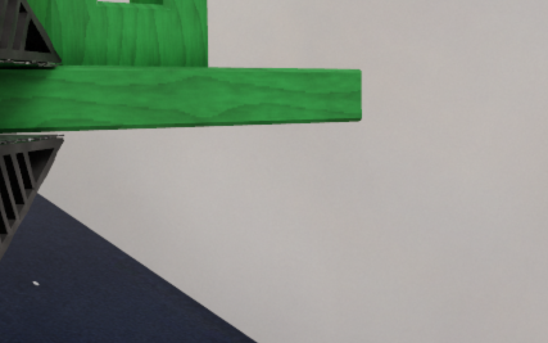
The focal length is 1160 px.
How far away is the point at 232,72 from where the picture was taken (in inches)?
10.98

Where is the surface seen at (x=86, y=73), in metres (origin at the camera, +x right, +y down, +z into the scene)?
(-0.040, -0.021, 0.251)

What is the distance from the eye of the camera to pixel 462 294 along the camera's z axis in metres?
0.73

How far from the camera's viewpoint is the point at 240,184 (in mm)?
875

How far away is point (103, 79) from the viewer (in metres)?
0.25

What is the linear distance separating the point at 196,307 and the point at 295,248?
84mm

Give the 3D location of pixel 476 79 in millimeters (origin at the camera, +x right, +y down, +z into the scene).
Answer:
(126, -57, 721)

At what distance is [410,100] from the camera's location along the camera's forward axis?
0.76 meters

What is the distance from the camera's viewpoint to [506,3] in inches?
27.74

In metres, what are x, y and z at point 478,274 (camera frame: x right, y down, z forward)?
(0.128, 0.064, 0.723)

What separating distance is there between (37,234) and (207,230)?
13.5 centimetres

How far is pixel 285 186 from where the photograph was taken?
2.761 feet

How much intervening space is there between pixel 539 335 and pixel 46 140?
508 millimetres

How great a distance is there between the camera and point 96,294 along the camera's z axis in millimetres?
824

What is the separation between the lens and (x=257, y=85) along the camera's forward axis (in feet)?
0.93

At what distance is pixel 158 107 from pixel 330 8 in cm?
55.4
